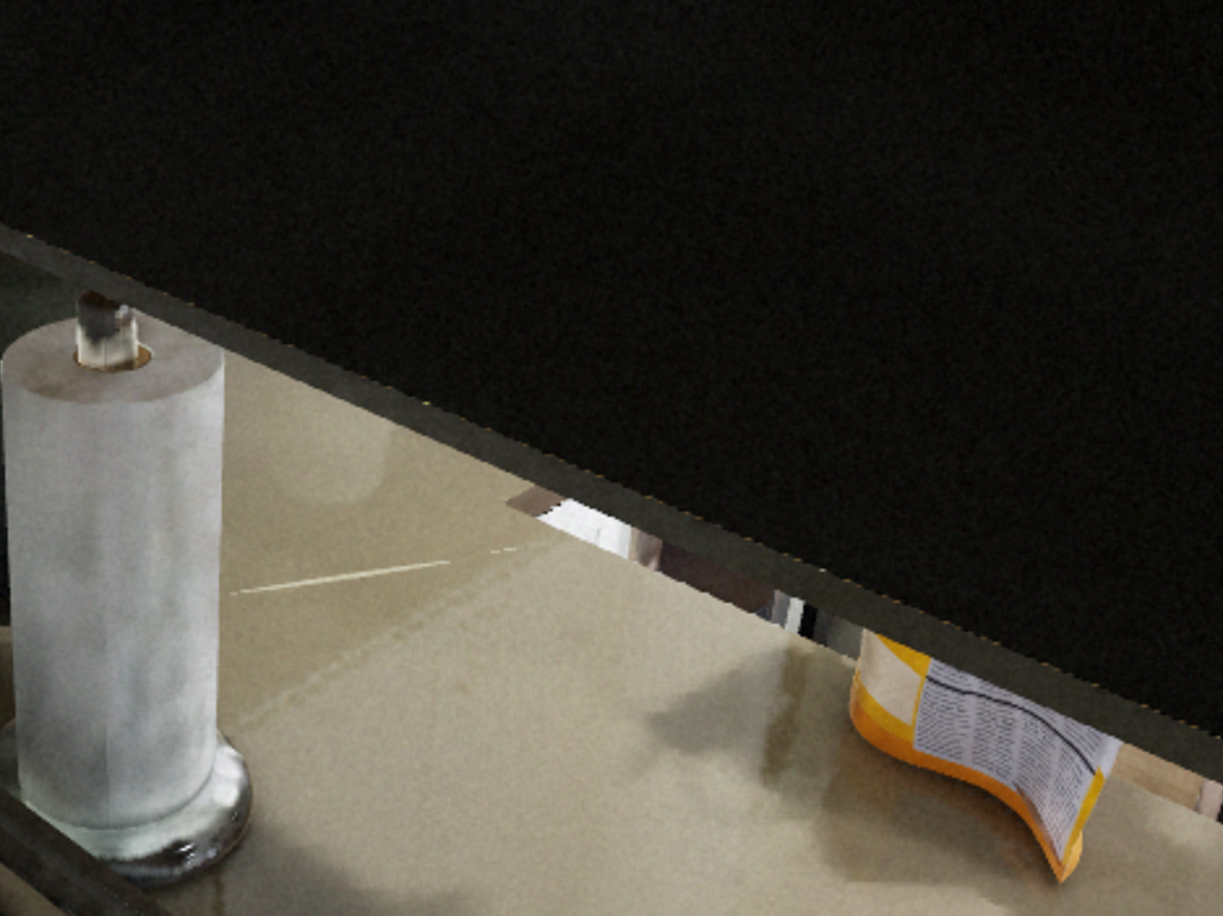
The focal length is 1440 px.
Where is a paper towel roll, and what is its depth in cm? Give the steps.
Location: (82, 705)
Edge pixels: (10, 572), (218, 572)
Size in the image = 218 − 10 = 208 px
Actual size ≈ 11.8 cm
Distance = focal length × actual size ÷ size in the image = 1440 × 11.8 ÷ 208 = 81.7 cm
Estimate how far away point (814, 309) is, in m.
0.382
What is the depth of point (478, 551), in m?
1.265
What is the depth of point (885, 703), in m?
1.037
